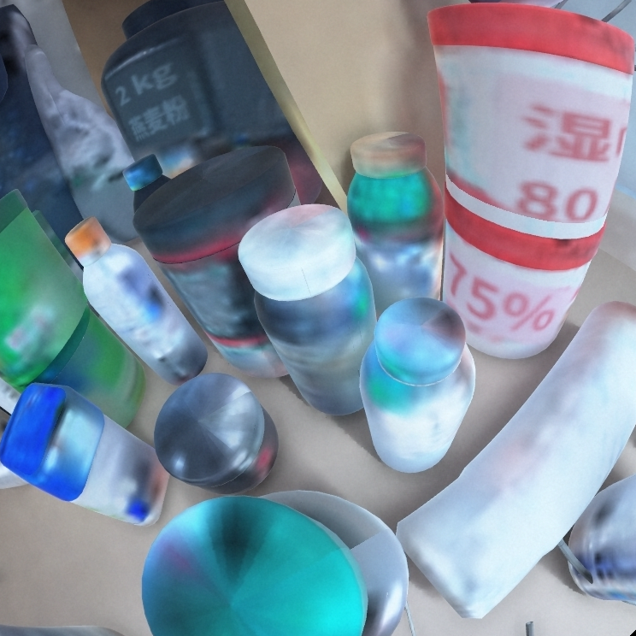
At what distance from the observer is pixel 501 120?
81 mm

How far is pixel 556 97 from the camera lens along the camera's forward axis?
0.201 ft

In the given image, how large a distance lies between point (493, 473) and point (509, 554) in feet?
0.101

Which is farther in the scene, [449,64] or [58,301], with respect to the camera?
[58,301]

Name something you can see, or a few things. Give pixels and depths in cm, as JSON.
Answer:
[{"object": "small white bottle", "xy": [144, 329], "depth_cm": 16.9}]

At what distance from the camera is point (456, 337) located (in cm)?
7.9

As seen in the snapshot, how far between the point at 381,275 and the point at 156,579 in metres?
0.151

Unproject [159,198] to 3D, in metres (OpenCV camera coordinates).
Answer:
(-0.082, -0.061, 0.137)

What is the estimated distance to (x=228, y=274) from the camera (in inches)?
5.21

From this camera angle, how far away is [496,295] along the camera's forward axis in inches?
5.46

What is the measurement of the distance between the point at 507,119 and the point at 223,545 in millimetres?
141

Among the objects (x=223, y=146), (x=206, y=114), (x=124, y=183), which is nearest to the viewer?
(x=206, y=114)

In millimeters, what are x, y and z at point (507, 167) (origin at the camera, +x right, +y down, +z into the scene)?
(72, -57, 92)

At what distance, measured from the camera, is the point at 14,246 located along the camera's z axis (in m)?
0.103

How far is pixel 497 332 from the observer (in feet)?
0.506

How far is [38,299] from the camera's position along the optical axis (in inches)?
4.74

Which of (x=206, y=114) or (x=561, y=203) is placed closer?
(x=561, y=203)

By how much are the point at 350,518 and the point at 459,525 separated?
1.83 inches
